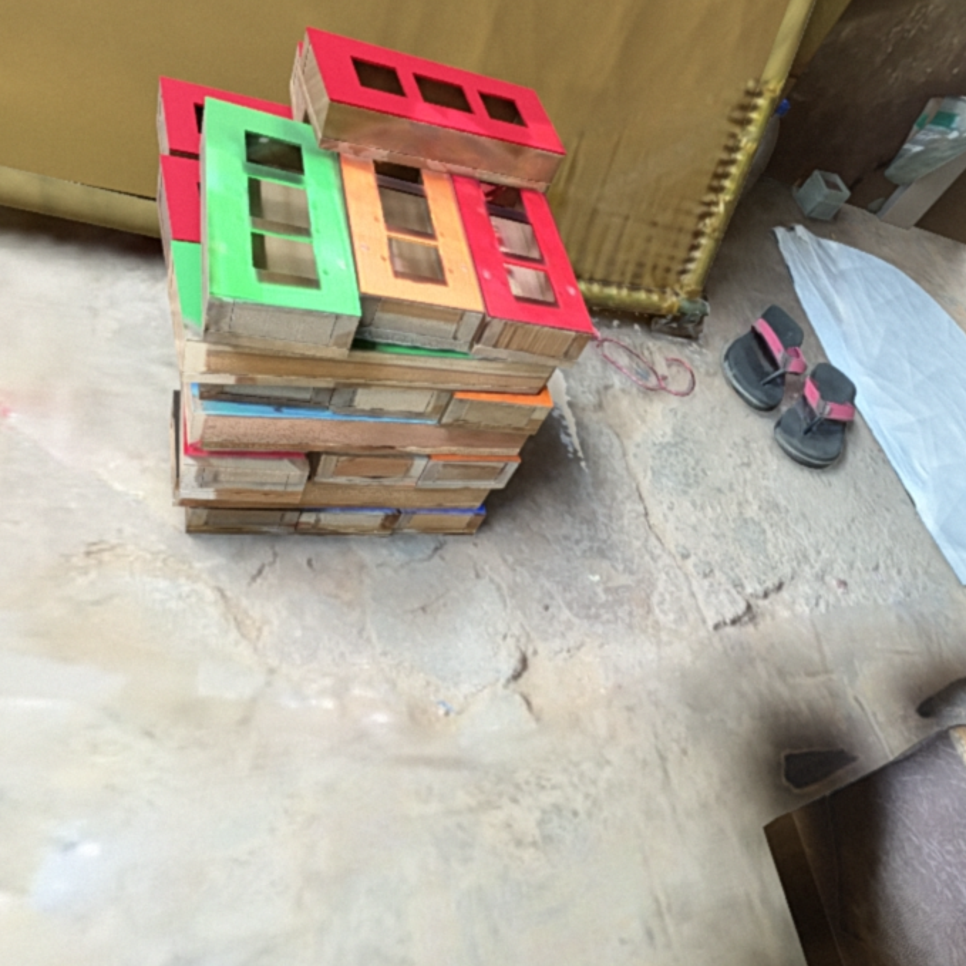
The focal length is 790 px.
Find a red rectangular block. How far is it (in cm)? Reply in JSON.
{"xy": [364, 113], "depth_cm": 53.0}
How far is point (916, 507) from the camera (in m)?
1.148
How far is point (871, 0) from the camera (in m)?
1.335
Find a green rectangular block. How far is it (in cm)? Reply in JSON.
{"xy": [256, 225], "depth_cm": 47.3}
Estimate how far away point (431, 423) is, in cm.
60.1
